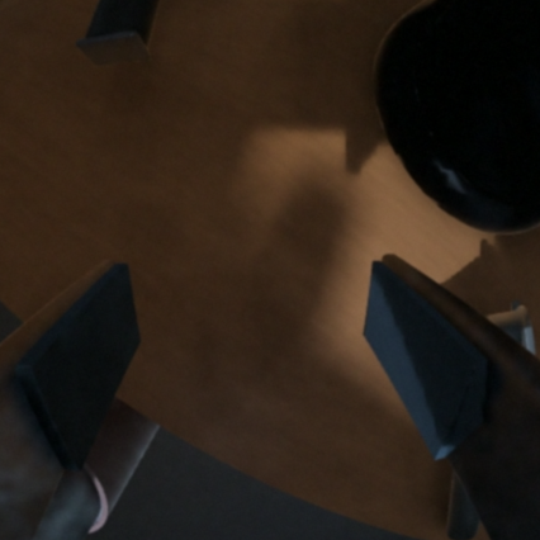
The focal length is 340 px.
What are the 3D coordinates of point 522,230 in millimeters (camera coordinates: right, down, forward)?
(155, -24, 164)

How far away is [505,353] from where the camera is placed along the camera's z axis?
36mm

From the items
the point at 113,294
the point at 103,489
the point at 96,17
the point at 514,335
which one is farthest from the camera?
the point at 103,489

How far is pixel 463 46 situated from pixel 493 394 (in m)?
0.23

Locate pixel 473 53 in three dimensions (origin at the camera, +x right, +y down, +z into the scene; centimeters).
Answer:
(13.6, -14.1, 16.0)

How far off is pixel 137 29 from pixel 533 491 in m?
0.15

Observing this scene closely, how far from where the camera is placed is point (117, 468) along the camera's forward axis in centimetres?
30.9

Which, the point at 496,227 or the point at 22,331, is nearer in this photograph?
the point at 22,331

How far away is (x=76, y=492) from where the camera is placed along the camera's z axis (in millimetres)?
236

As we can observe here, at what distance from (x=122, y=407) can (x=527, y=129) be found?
50.6 cm

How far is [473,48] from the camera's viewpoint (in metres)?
0.16

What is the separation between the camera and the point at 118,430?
0.35 metres

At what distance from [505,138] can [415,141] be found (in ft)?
0.25

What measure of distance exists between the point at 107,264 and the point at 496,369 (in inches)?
3.00

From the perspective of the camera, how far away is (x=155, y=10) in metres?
0.10

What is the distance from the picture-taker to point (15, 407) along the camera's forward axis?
3.2 cm

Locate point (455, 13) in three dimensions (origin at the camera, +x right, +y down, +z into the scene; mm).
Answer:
(114, -153, 138)

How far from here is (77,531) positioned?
213mm

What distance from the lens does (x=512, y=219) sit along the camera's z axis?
15.6cm

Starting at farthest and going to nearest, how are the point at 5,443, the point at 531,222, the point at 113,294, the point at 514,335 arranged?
1. the point at 531,222
2. the point at 514,335
3. the point at 113,294
4. the point at 5,443

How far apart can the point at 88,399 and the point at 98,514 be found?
366 mm

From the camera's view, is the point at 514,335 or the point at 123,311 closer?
the point at 123,311

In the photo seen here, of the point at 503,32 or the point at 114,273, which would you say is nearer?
the point at 114,273
